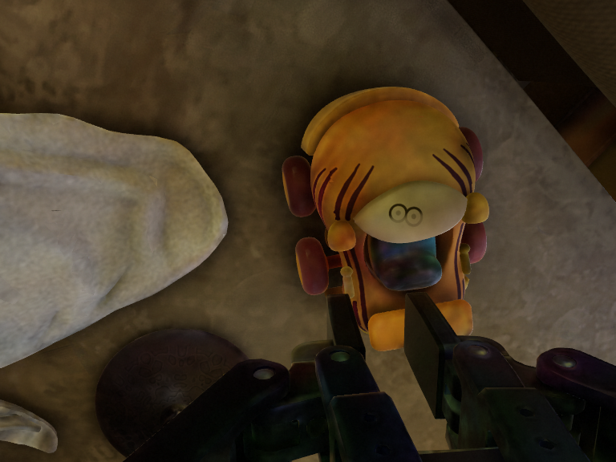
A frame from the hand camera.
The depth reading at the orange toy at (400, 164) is 227 millimeters.
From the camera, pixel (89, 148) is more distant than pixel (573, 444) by 149 millimeters.
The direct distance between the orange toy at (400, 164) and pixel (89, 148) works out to 138 millimeters.
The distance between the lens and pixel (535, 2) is 224 millimeters.
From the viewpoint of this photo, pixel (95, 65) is 250 millimeters away.
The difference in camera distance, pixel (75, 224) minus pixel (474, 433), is 132 millimeters.
